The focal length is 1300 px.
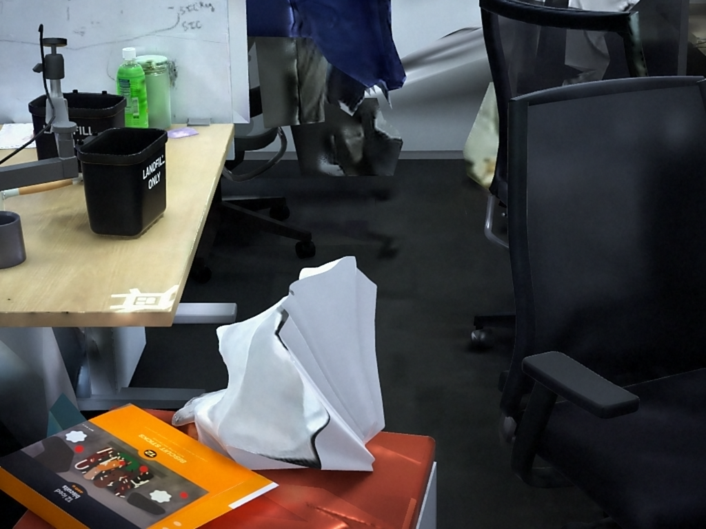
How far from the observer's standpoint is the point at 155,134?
2526 mm

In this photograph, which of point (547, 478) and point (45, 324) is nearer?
point (45, 324)

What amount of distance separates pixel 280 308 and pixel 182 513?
1.078 ft

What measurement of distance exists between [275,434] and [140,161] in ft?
2.343

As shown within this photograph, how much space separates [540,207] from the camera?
93.74 inches

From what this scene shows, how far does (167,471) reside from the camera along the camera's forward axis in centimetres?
191.6

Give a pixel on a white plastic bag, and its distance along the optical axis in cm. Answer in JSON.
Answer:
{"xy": [282, 379], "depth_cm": 188.8}

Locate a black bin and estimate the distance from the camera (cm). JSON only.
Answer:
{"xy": [125, 164], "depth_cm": 236.2}

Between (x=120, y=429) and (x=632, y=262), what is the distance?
3.407 ft

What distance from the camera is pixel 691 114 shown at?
250.2 centimetres

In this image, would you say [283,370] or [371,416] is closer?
[283,370]

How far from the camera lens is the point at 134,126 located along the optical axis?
3.055 metres

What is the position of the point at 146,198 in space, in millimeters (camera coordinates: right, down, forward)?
(-386, -123, 2433)

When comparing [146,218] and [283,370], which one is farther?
[146,218]

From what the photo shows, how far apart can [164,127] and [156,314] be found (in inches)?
43.93

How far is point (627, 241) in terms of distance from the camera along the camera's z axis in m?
2.478

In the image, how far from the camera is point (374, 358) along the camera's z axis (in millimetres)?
2023

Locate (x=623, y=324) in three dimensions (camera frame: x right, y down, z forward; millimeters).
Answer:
(520, 115, 2504)

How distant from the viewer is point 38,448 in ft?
6.489
